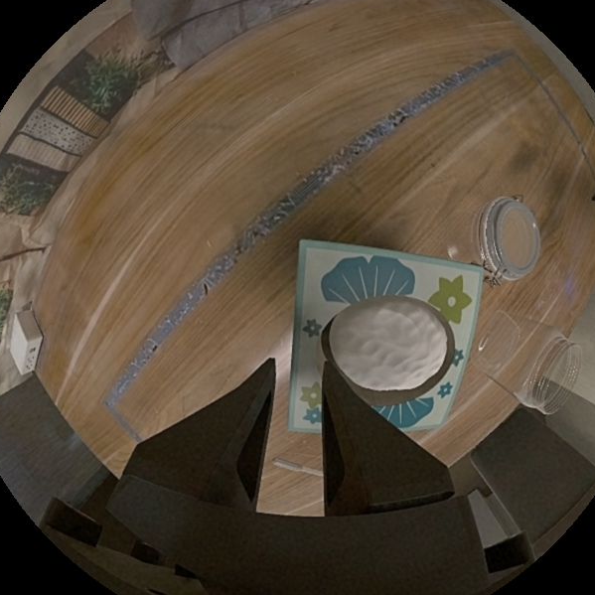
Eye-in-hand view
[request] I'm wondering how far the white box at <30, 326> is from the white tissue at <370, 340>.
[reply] 57.9 centimeters
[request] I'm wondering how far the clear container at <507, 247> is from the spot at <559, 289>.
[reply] 26.7 centimeters
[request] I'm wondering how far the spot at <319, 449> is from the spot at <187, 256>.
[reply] 29.7 centimeters
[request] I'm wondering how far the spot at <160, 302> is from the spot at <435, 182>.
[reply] 35.6 centimeters
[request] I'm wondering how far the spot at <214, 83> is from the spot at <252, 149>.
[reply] 13.0 centimeters
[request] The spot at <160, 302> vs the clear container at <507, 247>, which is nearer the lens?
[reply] The clear container at <507, 247>
